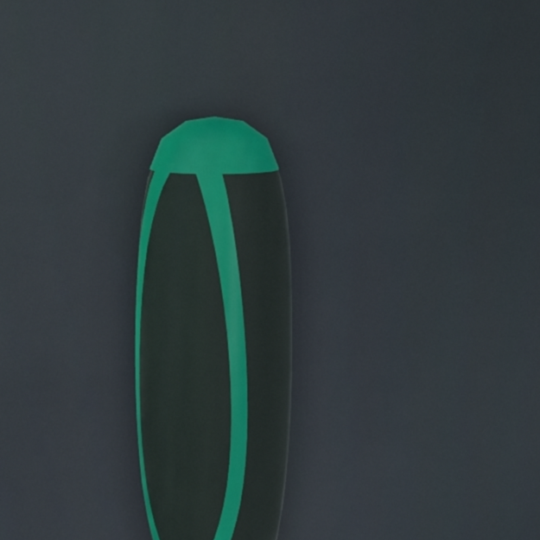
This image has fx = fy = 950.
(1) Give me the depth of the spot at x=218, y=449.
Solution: 11.4 centimetres
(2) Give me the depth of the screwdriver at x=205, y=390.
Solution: 11.3 centimetres
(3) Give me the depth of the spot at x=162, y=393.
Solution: 11.5 centimetres
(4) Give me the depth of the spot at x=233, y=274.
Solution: 11.1 centimetres
